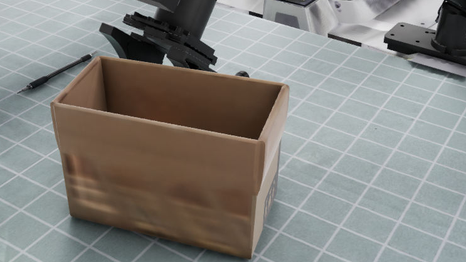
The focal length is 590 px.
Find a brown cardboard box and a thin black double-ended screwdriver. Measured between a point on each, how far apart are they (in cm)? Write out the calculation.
Brown cardboard box: pixel (148, 121), depth ≈ 48.8 cm
Thin black double-ended screwdriver: pixel (57, 72), depth ≈ 81.1 cm
Gap across the image ≈ 19.7 cm
Depth gap = 81.1 - 48.8 = 32.3 cm
Distance = √(gap across the image² + depth gap²) = √(19.7² + 32.3²) = 37.8 cm
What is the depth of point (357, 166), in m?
0.66
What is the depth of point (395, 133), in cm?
71.7
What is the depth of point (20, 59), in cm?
85.2
